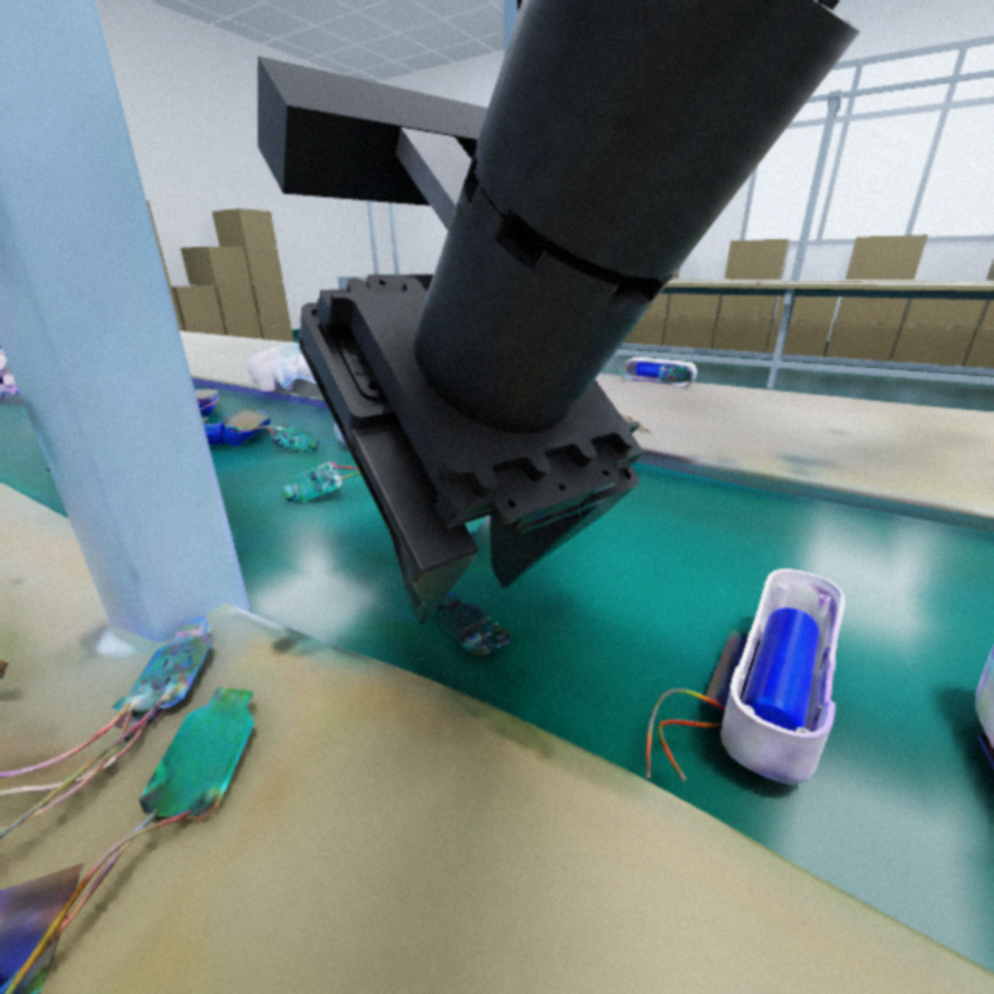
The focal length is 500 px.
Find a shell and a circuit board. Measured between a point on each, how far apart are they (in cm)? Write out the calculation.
Shell: at (780, 758), depth ≈ 14.2 cm
Circuit board: at (477, 623), depth ≈ 22.5 cm
Offset in the image plane ≈ 9.1 cm
Depth offset = 22.5 − 14.2 = 8.3 cm
Distance = √(offset in the image plane² + depth offset²) = √(9.1² + 8.3²) = 12.3 cm
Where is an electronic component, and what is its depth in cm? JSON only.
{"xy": [205, 780], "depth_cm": 14.3}
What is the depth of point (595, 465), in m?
0.165
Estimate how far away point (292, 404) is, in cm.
59.6
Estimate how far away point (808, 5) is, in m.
0.072
